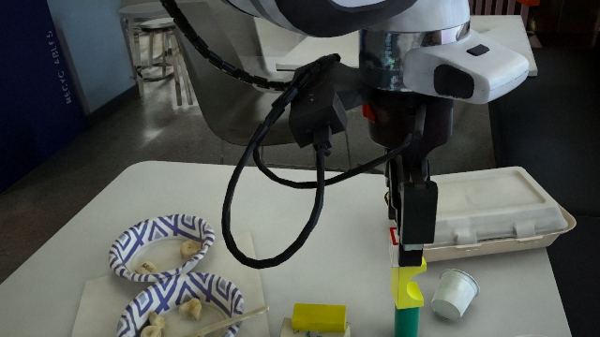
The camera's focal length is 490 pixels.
**Question:** The white cylinder seen at (448, 302) vs the bowl seen at (132, 249), which is nearer the lens?
**Answer:** The white cylinder

**Question:** The surface at (529, 266) vs the yellow block seen at (319, 314), which is nearer the lens?
**Answer:** The yellow block seen at (319, 314)

**Question:** The surface at (437, 323) vs the surface at (575, 243), which is nearer the lens?
**Answer:** The surface at (437, 323)

**Question:** The surface at (582, 307) vs the surface at (162, 235), which is nearer the lens?
**Answer:** The surface at (162, 235)

